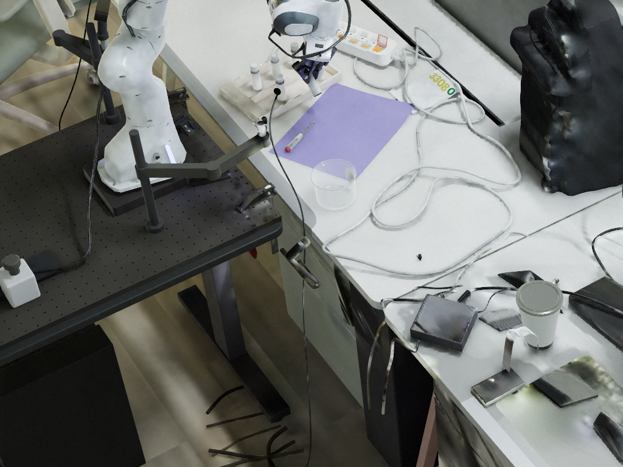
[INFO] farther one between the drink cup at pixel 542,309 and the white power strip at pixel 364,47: The white power strip.
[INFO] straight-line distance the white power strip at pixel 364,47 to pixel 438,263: 0.82 meters.
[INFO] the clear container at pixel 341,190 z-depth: 3.69 meters.
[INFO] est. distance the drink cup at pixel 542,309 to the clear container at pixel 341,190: 0.67 meters.
